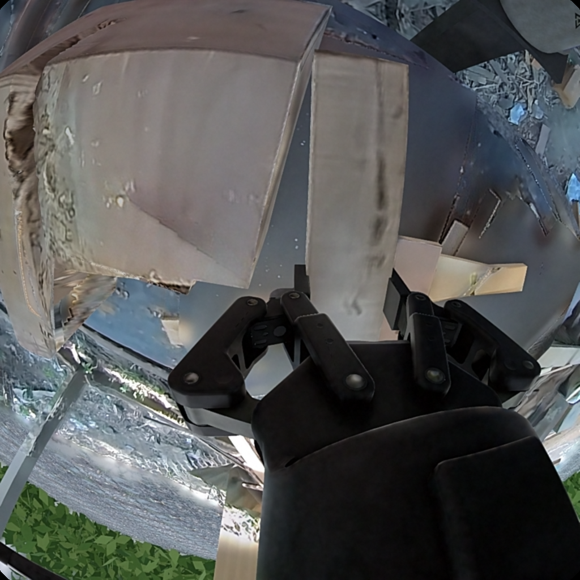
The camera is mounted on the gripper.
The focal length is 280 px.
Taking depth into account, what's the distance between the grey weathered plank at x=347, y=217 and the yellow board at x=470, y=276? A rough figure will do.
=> 33 cm
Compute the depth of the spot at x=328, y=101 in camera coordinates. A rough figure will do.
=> 11 cm
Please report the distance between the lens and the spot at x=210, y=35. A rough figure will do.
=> 13 cm
